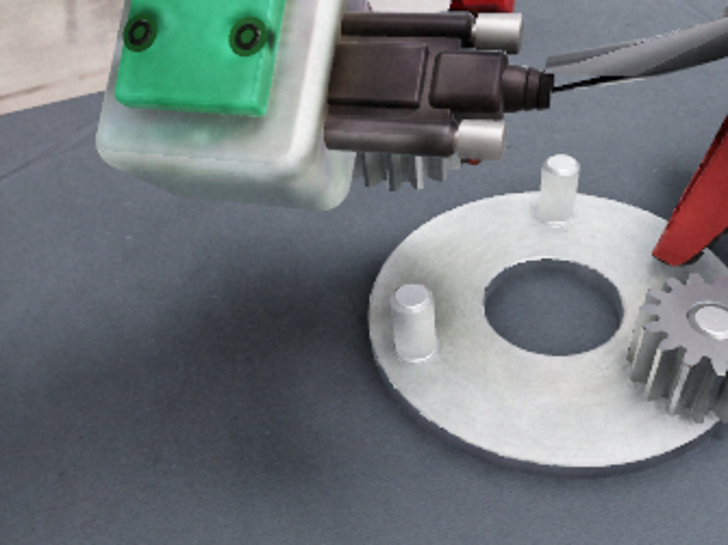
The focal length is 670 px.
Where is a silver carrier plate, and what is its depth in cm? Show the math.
Position in the image: (455, 359)
Edge pixels: (411, 234), (710, 435)
Size in the image = √((710 - 411)² + (435 - 234)²) = 360 px
Physical size ≈ 13.5 cm
Depth = focal length · physical size / size in the image = 670 · 13.5 / 360 = 25.1 cm
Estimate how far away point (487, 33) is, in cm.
10.6
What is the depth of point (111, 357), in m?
0.266
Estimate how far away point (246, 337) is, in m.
0.266
